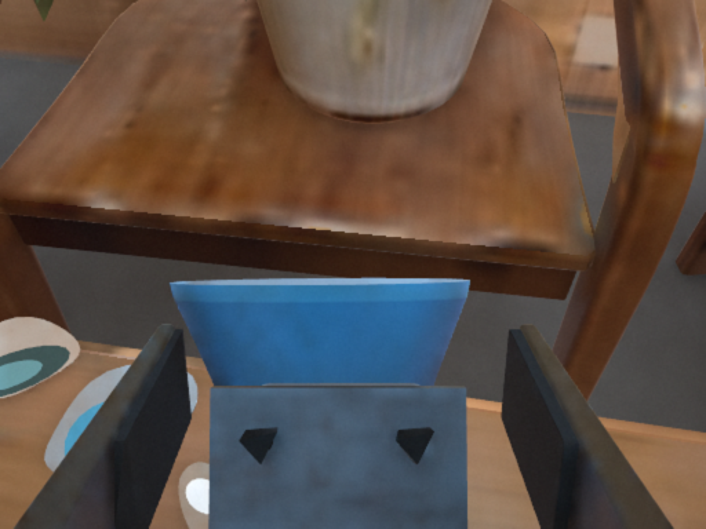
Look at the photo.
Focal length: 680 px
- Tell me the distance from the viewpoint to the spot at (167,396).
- The spot at (167,396) sits about 16.7 centimeters away.
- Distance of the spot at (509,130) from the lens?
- It's 72.5 centimeters away.
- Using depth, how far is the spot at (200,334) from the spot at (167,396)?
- I'd say 1.7 centimeters.
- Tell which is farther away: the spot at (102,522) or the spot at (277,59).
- The spot at (277,59), by depth.
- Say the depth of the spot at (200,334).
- The depth is 17.0 centimeters.
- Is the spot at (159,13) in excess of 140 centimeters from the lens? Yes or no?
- No.
